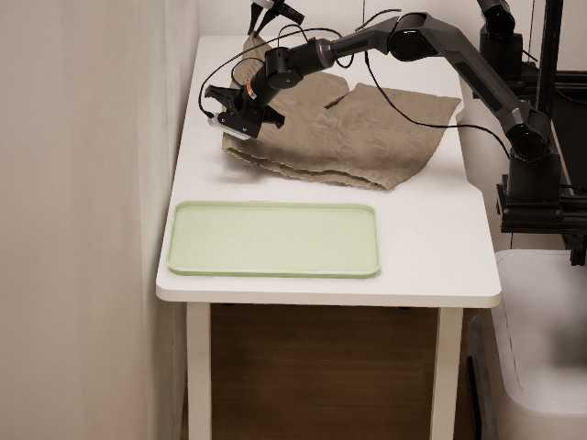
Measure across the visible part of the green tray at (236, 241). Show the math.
True span ≈ 37.9 cm
Opposite edges: (169, 237), (378, 241)
Apparent span = √((378 − 169)² + (241 − 237)²) = 209 px
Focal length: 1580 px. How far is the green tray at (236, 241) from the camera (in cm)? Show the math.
Distance = focal length × true span ÷ apparent span = 1580 × 37.9 ÷ 209 = 286.5 cm
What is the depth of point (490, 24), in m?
3.364
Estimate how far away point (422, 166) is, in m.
3.147
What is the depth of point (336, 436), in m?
3.530
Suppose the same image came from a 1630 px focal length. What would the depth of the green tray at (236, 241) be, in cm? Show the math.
Distance = focal length × true span ÷ apparent span = 1630 × 37.9 ÷ 209 = 295.6 cm
